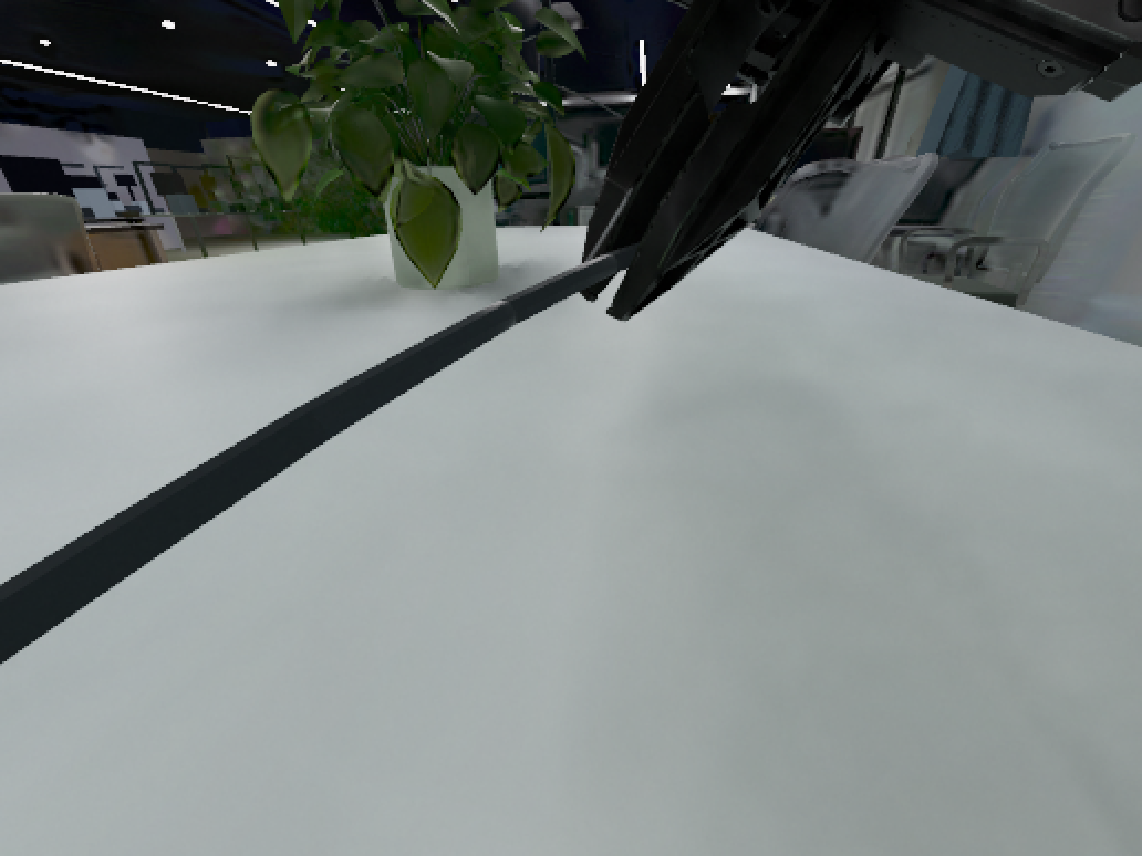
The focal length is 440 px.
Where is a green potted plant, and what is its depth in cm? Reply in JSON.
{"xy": [461, 244], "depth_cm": 48.1}
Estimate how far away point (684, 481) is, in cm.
15.2
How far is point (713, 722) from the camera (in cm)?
8.2
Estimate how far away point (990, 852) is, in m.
0.07
